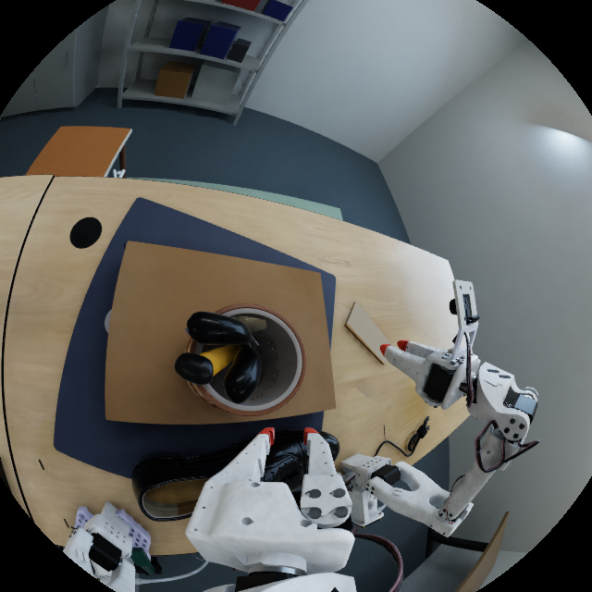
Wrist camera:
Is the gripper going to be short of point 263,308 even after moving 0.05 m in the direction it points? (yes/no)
Yes

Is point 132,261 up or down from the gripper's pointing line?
up

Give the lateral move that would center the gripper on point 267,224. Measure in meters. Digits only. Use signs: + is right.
-0.049

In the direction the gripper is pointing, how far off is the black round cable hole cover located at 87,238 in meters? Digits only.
0.114

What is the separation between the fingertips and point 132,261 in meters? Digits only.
0.244

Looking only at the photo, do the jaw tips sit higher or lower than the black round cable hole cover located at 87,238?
Lower

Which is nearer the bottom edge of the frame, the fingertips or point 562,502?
Point 562,502

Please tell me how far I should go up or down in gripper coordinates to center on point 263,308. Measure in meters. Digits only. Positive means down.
-0.078

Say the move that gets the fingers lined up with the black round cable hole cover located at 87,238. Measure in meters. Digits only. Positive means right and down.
(-0.302, -0.169)

